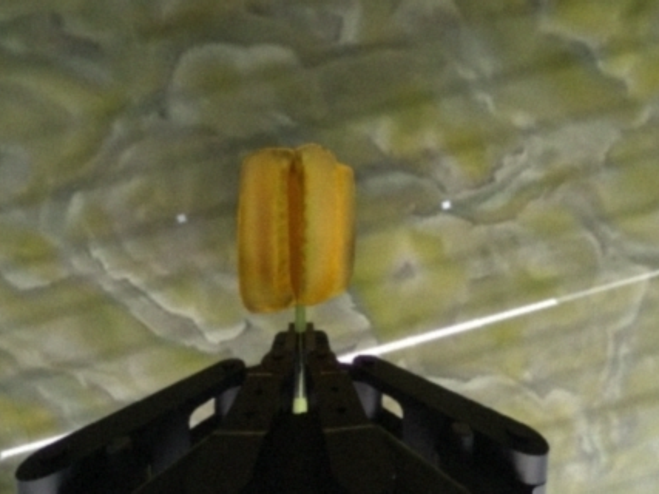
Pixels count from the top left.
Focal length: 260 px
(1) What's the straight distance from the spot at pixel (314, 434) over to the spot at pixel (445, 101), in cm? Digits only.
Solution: 21.4
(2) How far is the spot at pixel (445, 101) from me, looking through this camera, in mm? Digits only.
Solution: 191
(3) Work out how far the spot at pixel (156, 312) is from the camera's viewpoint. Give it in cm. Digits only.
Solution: 18.6
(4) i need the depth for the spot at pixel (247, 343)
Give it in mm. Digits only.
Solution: 196
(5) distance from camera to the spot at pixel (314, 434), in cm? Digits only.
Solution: 6.8
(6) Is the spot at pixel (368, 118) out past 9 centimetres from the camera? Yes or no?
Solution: Yes.
